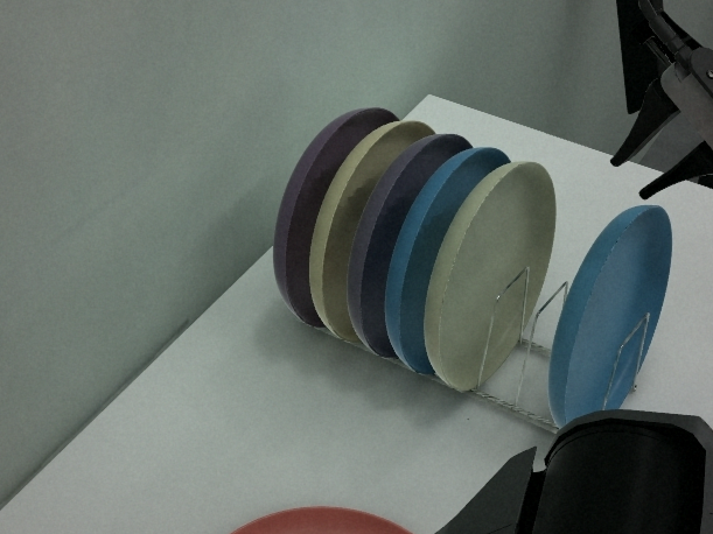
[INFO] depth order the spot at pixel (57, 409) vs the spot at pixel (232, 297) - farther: the spot at pixel (232, 297)
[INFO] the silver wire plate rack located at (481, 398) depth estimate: 108.0 centimeters
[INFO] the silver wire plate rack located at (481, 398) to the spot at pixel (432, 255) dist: 12.8 centimeters
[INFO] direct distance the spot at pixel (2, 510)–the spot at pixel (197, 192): 30.0 centimeters
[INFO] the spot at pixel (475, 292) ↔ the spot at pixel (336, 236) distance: 12.5 centimeters
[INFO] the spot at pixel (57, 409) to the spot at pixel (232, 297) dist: 22.9 centimeters
